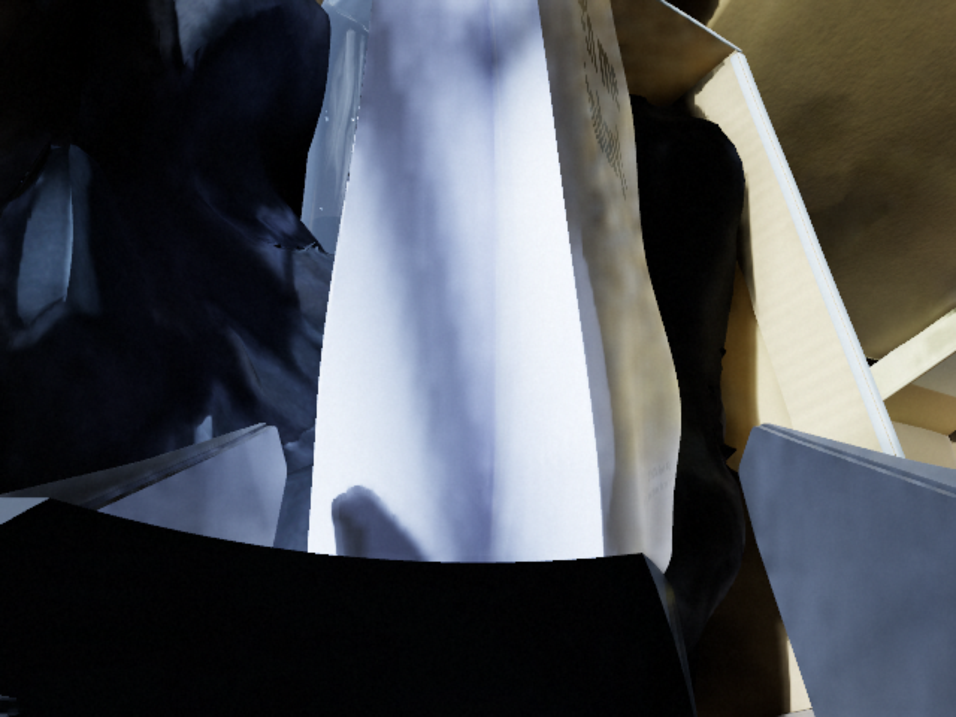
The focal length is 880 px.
[INFO] closest to claw, point x=9, y=396 or point x=710, y=64: Point x=9, y=396.
[INFO] point x=640, y=318 forward separation from fingertips along the approach axis: 3 in.
